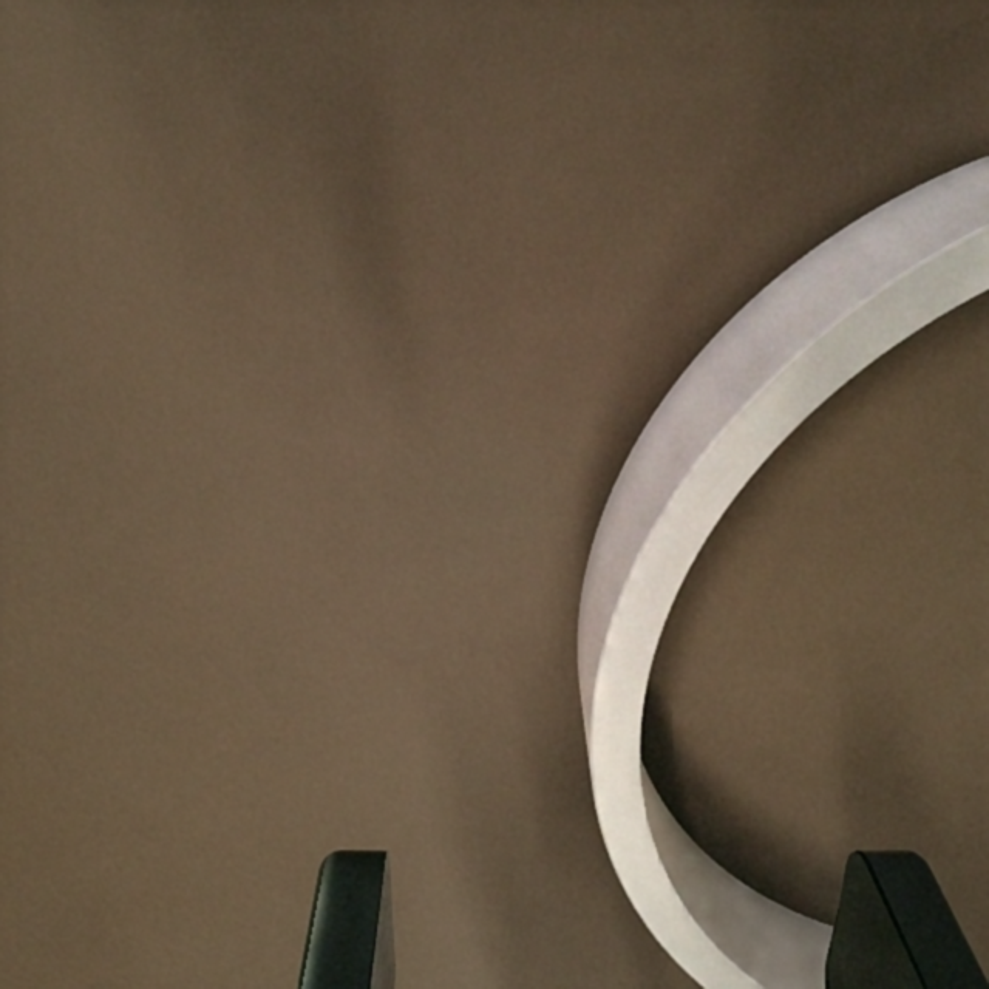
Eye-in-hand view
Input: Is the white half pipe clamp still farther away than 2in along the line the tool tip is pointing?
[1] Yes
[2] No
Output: [2] No
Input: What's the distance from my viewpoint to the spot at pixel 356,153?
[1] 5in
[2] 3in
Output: [1] 5in
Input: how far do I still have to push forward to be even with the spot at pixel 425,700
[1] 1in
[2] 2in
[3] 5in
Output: [2] 2in
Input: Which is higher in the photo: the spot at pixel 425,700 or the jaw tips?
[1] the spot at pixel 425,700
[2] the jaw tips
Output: [1] the spot at pixel 425,700
